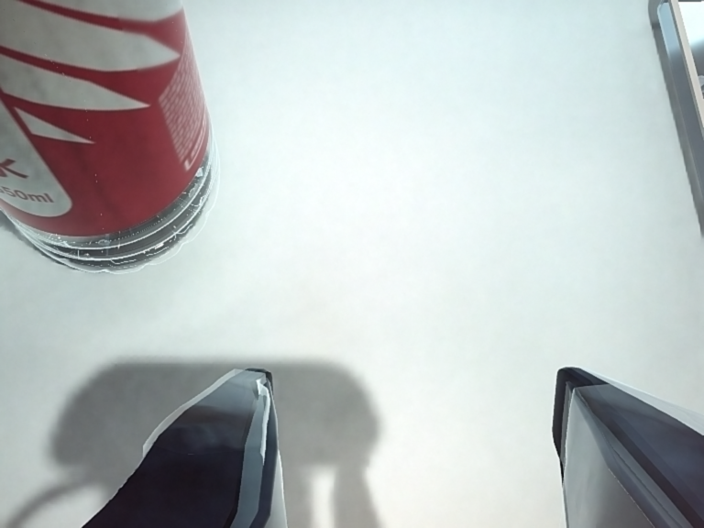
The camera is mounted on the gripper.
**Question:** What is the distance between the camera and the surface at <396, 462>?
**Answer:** From the viewpoint of this photo, the surface at <396, 462> is 21.0 cm away.

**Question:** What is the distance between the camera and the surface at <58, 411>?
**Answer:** From the viewpoint of this photo, the surface at <58, 411> is 21.0 cm away.

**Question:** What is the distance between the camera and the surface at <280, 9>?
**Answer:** From the viewpoint of this photo, the surface at <280, 9> is 26.2 cm away.

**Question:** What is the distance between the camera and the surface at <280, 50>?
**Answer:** From the viewpoint of this photo, the surface at <280, 50> is 25.6 cm away.

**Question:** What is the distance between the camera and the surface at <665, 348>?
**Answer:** From the viewpoint of this photo, the surface at <665, 348> is 22.6 cm away.

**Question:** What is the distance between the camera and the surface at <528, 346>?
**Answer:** From the viewpoint of this photo, the surface at <528, 346> is 22.4 cm away.

